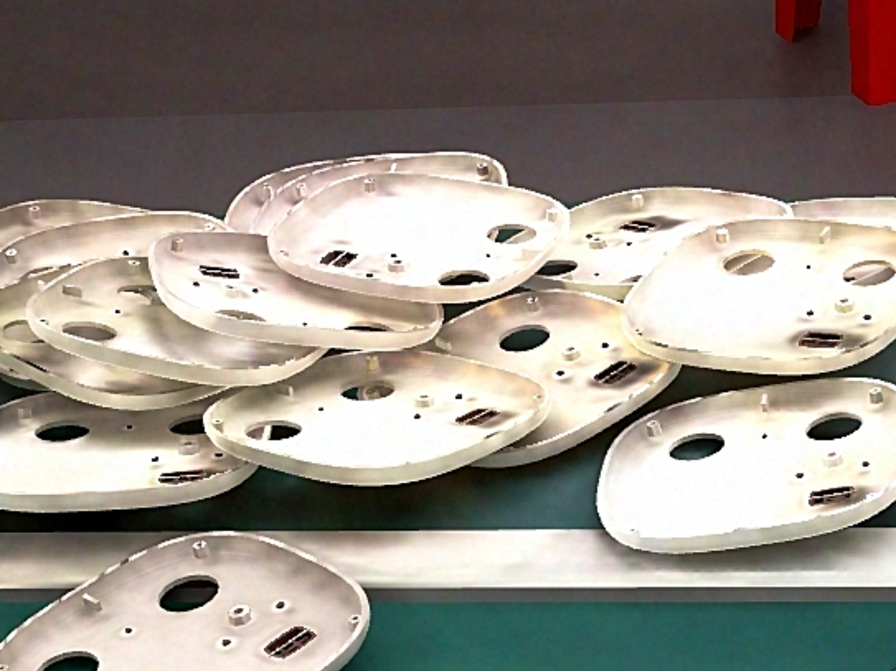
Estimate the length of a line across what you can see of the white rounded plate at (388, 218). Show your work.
True size ≈ 11.0 cm
Edges: (282, 217), (551, 255)
Apparent size = √((551 − 282)² + (255 − 217)²) = 272 px
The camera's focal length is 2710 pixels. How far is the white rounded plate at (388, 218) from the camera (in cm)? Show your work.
Distance = focal length × true size ÷ apparent size = 2710 × 11.0 ÷ 272 = 109.6 cm
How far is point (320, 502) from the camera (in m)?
0.93
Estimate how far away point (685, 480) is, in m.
0.91
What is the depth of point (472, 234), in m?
1.06
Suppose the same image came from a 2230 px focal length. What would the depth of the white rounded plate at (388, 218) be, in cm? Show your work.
Distance = focal length × true size ÷ apparent size = 2230 × 11.0 ÷ 272 = 90.2 cm
